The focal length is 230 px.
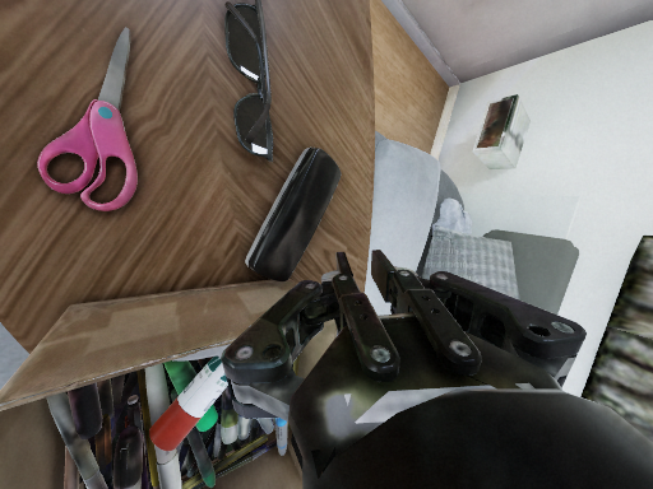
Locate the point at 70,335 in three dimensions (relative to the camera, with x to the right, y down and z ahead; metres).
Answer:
(-0.167, 0.059, 0.148)

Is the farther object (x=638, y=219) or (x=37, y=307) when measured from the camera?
(x=638, y=219)

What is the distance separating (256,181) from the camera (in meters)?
0.252

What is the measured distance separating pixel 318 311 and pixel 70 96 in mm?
234

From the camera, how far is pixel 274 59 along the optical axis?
23.8 centimetres

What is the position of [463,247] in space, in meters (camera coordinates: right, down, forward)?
(0.676, 0.016, 1.122)

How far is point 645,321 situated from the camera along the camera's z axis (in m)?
1.025

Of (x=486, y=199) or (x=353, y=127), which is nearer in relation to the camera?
(x=353, y=127)

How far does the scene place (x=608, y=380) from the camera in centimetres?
107.6

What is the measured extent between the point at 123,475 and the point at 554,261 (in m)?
1.609

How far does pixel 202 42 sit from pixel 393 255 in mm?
681

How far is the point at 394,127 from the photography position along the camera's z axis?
1675mm

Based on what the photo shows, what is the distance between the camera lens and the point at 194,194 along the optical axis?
220mm

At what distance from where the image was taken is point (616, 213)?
114.7 centimetres

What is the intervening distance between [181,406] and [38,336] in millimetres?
124

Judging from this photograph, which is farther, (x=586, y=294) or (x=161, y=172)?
(x=586, y=294)

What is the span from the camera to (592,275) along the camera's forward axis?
1177 mm
